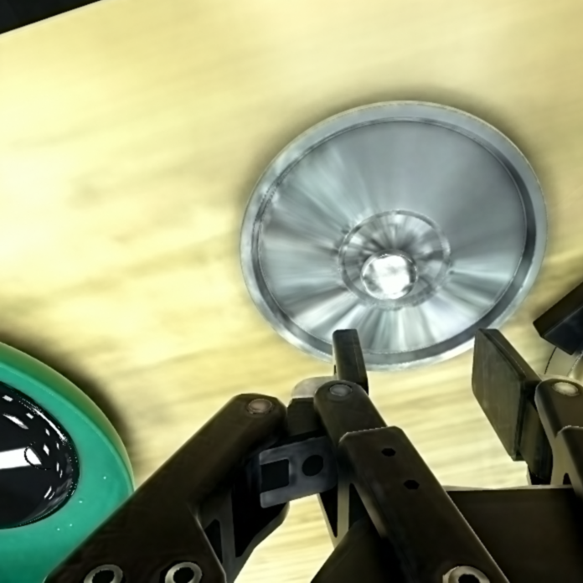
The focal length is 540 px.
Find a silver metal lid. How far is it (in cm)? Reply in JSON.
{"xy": [397, 251], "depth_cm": 20.0}
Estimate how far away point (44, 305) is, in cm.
22.8
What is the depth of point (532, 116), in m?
0.190
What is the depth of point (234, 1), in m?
0.170
